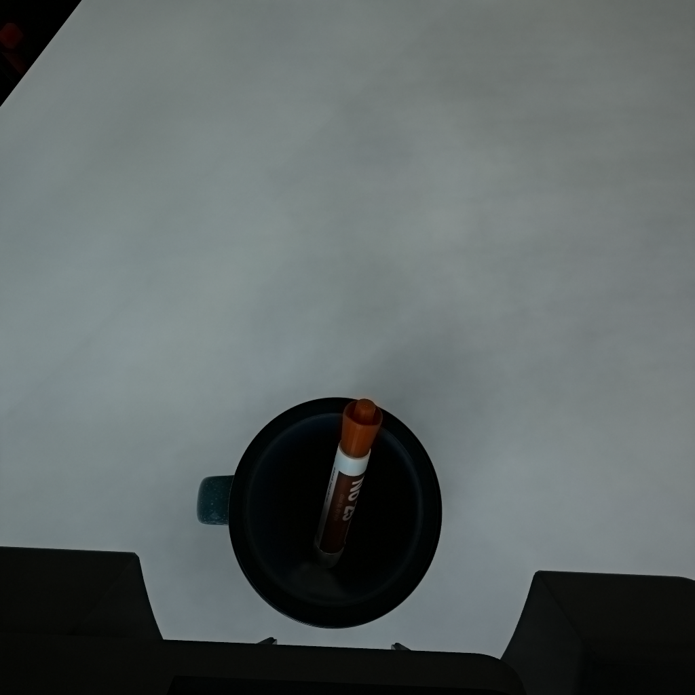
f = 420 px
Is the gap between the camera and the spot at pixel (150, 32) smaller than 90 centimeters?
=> Yes.
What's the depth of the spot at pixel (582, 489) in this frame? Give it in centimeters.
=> 28 centimeters.
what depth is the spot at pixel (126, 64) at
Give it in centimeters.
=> 48 centimeters.
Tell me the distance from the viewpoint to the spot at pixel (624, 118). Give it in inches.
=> 15 inches.
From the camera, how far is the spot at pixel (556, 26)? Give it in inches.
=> 17 inches.
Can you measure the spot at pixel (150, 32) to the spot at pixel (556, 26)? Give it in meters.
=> 0.45 meters.
